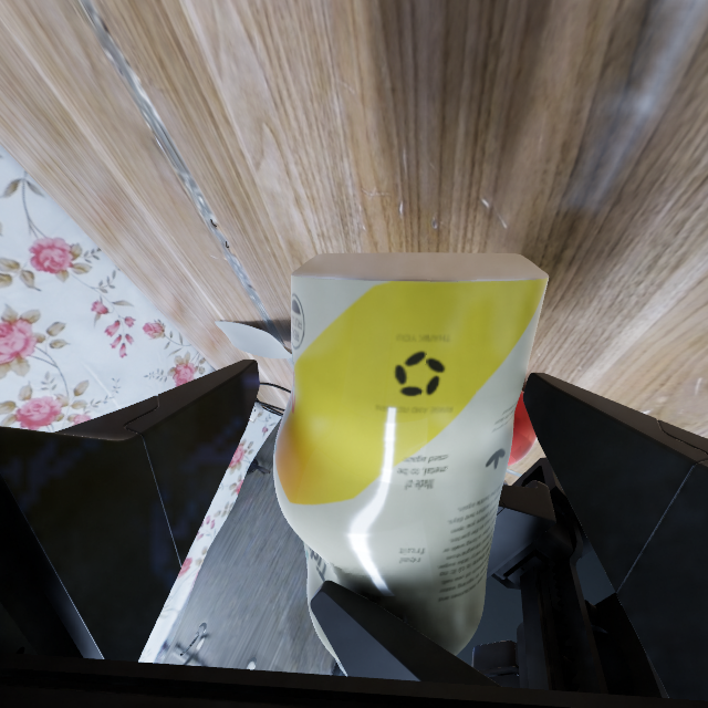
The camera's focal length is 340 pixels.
Find the distance between point column 431, row 518 and point column 243, row 383. Use cm. Roughly is fine.
6 cm.
What is the depth value of point column 431, row 518 (cm)? Roughly is fine.
9 cm.
between point column 477, row 367 and point column 403, row 41 which is further from camera
Point column 403, row 41.
Where along the depth axis is point column 644, row 189, counting from the camera (cm)? Roughly is fine.
16 cm.
Along the viewing direction, how far away is point column 352, row 443 (cm)? Roughly is fine.
8 cm.
What's the camera's distance to point column 643, row 174 (cm)? Roughly is fine.
16 cm.
What is the distance between the camera and point column 243, row 383 (cm)? Roughly is fine.
10 cm.
Please compute the straight-line distance between point column 403, row 41 and point column 643, row 174. Use cm. Roughly is fine.
12 cm.
